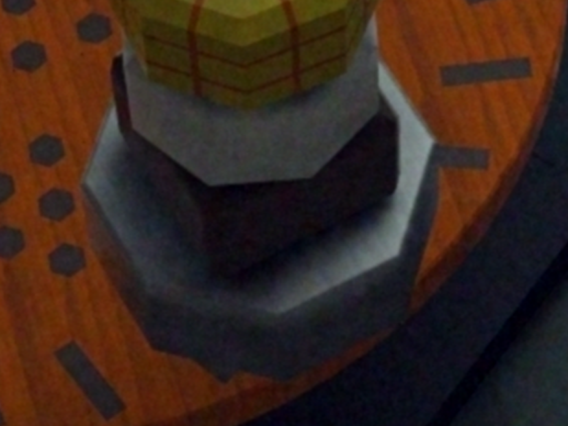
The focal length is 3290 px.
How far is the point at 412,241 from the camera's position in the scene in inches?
15.32

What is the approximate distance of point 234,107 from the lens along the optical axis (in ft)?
1.158

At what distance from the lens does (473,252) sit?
563mm

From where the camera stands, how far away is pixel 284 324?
1.254ft

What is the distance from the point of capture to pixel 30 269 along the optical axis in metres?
0.453

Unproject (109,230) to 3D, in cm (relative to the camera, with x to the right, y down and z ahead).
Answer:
(-2.1, 0.2, 38.8)

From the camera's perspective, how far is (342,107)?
0.363m

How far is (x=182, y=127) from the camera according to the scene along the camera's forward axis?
0.361 meters

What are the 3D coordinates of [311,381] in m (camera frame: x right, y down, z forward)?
(0.004, 0.023, 0.450)

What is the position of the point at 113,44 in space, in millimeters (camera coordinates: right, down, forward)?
(-24, -24, 471)

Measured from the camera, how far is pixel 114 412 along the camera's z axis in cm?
44.2

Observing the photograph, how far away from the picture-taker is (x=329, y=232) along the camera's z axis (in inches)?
15.21
